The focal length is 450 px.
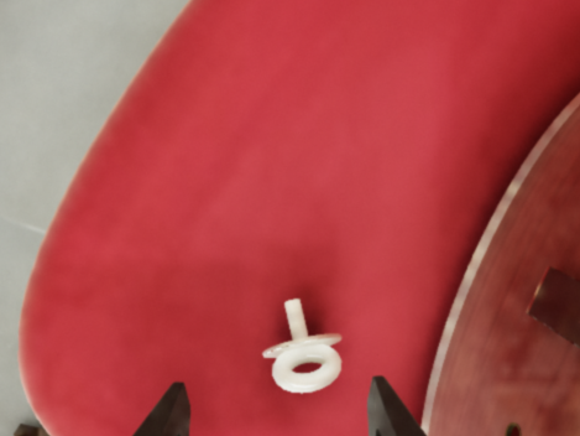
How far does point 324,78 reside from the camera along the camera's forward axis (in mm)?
143

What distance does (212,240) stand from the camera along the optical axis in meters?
0.148

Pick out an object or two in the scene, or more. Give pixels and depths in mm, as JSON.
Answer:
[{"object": "small off-white ring peg", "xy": [318, 346], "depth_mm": 145}]

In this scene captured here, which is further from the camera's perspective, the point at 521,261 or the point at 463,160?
the point at 463,160

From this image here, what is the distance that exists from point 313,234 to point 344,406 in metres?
0.073

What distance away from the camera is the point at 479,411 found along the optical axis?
0.130 m

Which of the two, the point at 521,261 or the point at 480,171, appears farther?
the point at 480,171

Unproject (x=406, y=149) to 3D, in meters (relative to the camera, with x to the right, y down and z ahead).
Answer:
(0.040, -0.024, 0.153)

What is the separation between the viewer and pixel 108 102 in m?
0.552

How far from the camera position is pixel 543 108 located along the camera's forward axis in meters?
0.159

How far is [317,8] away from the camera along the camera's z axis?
0.140 meters

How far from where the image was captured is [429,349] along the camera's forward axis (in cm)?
17.1

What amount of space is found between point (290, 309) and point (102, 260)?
6.7cm

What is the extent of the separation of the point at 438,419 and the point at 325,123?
11.9 centimetres

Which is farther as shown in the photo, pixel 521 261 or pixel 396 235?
pixel 396 235

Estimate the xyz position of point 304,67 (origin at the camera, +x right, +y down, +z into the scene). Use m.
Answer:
(0.005, -0.049, 0.142)

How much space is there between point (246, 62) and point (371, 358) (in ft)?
0.385

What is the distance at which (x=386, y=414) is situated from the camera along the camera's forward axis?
10.1 cm
